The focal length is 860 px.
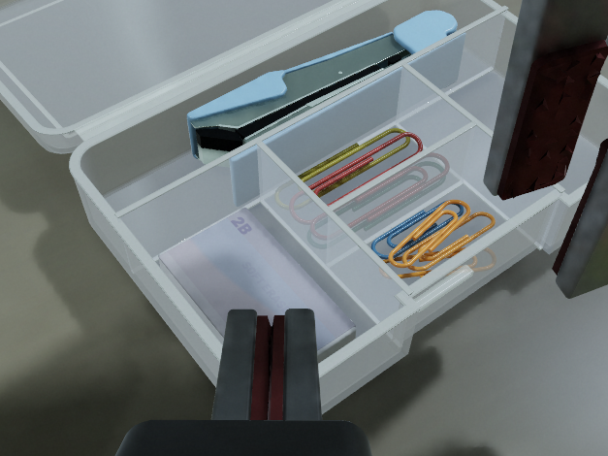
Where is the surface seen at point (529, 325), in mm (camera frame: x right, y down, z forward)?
(60, 26, 228)

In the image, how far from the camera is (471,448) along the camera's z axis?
0.206 metres

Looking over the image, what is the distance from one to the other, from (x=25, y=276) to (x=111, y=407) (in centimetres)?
5.0

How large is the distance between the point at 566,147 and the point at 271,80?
10.1 centimetres

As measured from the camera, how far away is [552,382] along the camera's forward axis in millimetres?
217

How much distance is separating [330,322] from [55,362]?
0.072 meters

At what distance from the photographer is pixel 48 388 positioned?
21.6 centimetres

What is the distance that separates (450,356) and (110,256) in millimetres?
98

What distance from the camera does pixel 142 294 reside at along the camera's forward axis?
0.233m

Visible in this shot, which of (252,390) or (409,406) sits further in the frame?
(409,406)

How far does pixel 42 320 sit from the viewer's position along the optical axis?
0.228 meters

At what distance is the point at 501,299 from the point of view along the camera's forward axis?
0.764ft

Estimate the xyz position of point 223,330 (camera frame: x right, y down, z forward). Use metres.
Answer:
(-0.020, 0.025, 0.212)

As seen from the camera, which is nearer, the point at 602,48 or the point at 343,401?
the point at 602,48

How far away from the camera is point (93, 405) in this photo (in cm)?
21.3

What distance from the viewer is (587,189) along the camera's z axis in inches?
6.29
